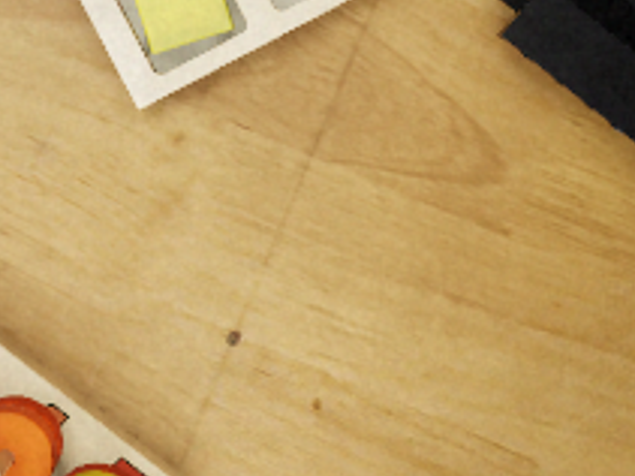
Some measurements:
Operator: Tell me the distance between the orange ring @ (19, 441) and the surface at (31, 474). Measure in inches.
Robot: The distance is about 0.5 in.
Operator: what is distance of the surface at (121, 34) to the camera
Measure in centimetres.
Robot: Approximately 51.6 cm.
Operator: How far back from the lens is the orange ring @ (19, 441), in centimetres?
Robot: Roughly 52.2 cm from the viewpoint.
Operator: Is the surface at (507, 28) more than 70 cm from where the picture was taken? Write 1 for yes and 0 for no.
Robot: 0
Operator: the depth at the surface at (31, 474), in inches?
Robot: Roughly 20.6 in.
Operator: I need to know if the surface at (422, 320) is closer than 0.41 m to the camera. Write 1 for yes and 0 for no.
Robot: 0
